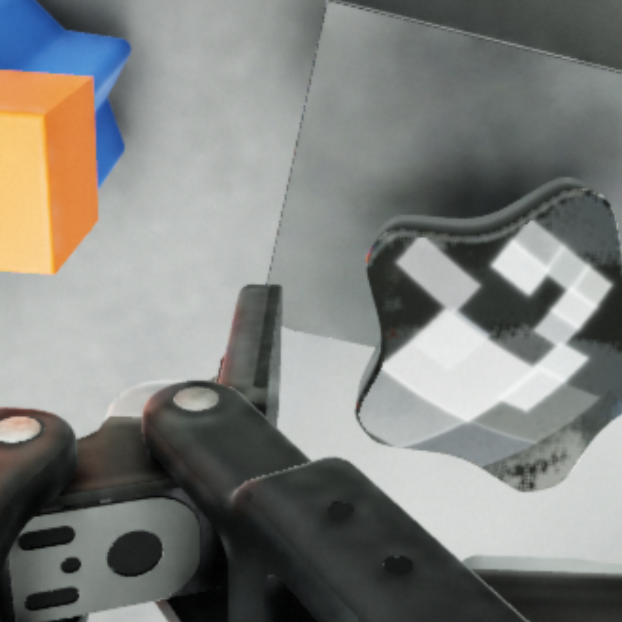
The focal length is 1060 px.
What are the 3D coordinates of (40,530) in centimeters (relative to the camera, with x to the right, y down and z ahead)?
(-2.8, 2.3, 11.2)

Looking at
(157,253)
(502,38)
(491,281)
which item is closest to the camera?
(491,281)

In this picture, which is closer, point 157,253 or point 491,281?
point 491,281

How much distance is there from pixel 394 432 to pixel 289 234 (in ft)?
0.154

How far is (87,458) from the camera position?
118mm

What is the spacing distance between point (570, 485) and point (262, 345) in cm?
16.3

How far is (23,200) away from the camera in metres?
0.174

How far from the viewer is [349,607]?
0.271 feet

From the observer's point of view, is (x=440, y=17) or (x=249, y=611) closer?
(x=249, y=611)

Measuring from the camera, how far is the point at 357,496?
95 mm

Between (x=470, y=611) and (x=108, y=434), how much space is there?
0.056 m

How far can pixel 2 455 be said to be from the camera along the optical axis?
0.108 meters

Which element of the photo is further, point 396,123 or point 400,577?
point 396,123

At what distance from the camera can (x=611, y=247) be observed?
14.9cm

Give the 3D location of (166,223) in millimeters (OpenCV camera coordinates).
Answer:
(-33, -20, 250)

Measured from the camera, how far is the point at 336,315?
0.655 ft

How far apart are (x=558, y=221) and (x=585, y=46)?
2.00 inches

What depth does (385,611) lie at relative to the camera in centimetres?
8.1

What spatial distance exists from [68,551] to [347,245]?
9.4 centimetres

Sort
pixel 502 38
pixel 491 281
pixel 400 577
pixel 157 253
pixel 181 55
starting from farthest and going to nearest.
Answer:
pixel 157 253
pixel 181 55
pixel 502 38
pixel 491 281
pixel 400 577

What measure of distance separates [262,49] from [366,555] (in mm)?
164

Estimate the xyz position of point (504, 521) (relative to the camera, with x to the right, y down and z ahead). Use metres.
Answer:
(0.052, 0.057, 0.283)

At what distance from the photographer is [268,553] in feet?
0.307
